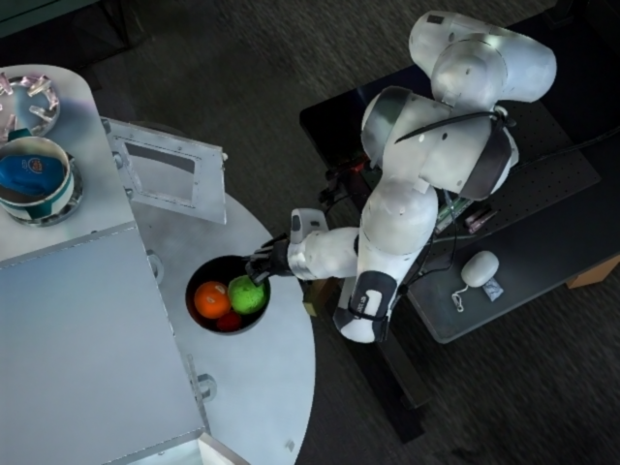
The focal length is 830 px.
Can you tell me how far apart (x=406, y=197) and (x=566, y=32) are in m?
1.024

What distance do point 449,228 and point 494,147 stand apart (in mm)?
574

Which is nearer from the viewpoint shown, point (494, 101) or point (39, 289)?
point (39, 289)

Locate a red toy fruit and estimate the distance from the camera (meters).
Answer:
(231, 319), 1.616 meters

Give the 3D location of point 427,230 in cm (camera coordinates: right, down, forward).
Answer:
(17.1, -0.4, 120.5)

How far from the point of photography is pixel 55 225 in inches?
52.43

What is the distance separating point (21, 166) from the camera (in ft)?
4.181

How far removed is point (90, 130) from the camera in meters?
1.418

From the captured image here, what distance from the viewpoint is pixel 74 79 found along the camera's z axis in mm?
1463

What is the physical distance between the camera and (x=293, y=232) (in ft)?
4.963

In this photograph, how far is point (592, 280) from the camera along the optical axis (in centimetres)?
264.0

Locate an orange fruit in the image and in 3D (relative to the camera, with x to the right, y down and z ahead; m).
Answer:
[217, 300], at (-0.181, 0.133, 1.623)

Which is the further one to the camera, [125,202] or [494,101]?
[125,202]

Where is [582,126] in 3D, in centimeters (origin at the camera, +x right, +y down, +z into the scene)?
(60.6, -23.6, 184.7)

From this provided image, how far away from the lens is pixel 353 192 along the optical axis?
5.712 ft

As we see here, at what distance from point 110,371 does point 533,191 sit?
1.149 meters

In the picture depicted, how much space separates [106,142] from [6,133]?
0.528 feet

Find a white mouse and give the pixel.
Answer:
(470,273)

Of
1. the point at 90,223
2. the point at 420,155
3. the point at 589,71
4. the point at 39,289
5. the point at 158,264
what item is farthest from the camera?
the point at 589,71

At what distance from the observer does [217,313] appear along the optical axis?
162.5 cm
